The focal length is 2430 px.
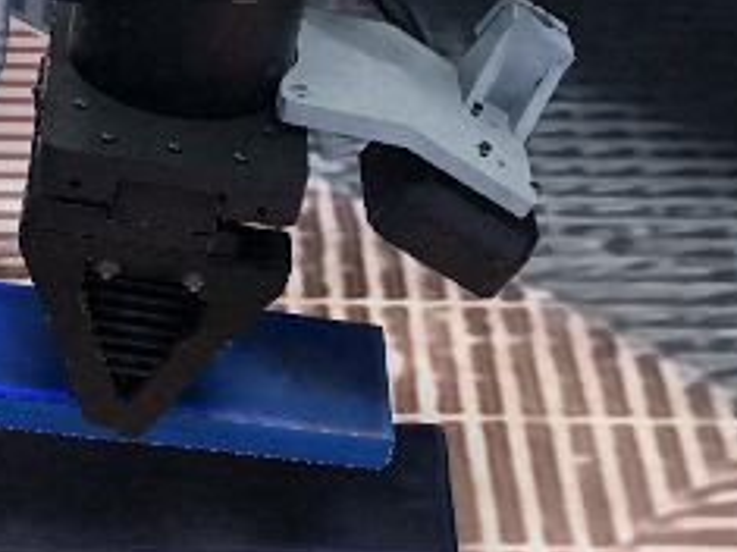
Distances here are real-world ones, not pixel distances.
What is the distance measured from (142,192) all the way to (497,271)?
0.096 meters

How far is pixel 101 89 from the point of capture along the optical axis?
23.30 inches

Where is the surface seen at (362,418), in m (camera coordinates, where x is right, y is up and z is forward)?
(-0.002, -0.038, 0.651)

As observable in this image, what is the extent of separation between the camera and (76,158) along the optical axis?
0.568m

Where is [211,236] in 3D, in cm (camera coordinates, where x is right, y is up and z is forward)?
(-3.8, 0.9, 58.7)

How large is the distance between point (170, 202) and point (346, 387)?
0.105m

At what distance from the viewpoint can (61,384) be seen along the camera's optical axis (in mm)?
641

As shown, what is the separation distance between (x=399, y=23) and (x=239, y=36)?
0.111 m

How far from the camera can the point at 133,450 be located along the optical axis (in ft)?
2.327

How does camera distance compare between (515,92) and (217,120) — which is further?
(515,92)

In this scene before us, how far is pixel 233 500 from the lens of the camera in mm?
694

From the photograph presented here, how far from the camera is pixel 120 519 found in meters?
0.683

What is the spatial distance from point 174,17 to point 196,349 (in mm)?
91

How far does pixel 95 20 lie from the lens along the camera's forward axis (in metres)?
0.586

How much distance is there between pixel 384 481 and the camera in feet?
2.314

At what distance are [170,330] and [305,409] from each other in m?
0.051

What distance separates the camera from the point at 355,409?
2.147 ft

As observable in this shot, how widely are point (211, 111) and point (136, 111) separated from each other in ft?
0.060

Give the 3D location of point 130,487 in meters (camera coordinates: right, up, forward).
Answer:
(-0.068, -0.061, 0.695)
